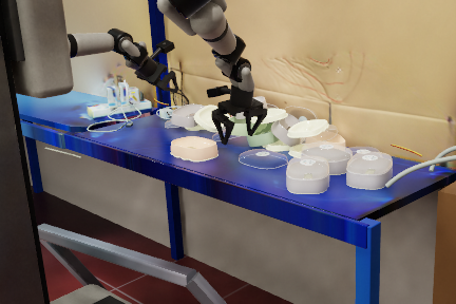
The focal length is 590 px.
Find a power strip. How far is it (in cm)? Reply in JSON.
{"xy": [99, 114], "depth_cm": 205.2}
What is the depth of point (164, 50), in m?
1.81
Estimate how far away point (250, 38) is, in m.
1.79
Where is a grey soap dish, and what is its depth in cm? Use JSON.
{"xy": [176, 117], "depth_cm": 184.8}
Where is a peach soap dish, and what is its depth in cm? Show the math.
Pixel: (206, 151)
Opposite edges: (171, 148), (217, 148)
Size in pixels = 217 - 171 = 46 px
Actual size ~ 12.8 cm
Distance = focal length * actual size / size in pixels = 590 * 12.8 / 46 = 164.2 cm
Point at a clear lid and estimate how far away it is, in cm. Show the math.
Pixel: (265, 157)
Opposite edges: (238, 158), (286, 158)
Size in pixels = 286 - 238 = 48 px
Actual size ~ 12.7 cm
Distance = focal length * actual size / size in pixels = 590 * 12.7 / 48 = 156.1 cm
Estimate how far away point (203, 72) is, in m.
1.98
